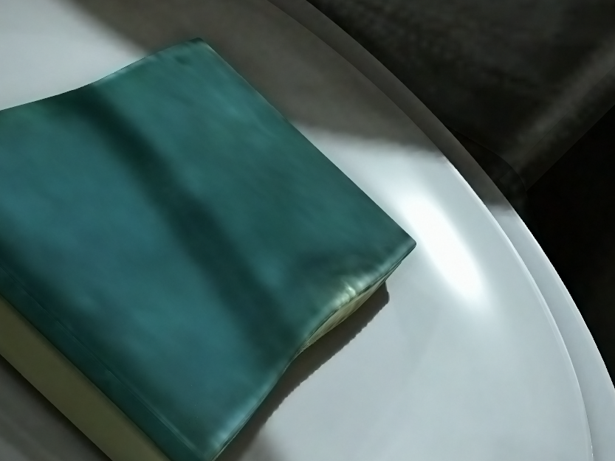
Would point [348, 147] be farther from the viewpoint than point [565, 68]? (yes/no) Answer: no
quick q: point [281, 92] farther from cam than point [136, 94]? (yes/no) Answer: yes
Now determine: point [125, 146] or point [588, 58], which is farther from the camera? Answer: point [588, 58]
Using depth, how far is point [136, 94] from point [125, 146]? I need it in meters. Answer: about 0.020 meters
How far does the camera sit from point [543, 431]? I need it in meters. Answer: about 0.258 meters
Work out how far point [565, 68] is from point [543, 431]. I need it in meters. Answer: about 0.168 meters
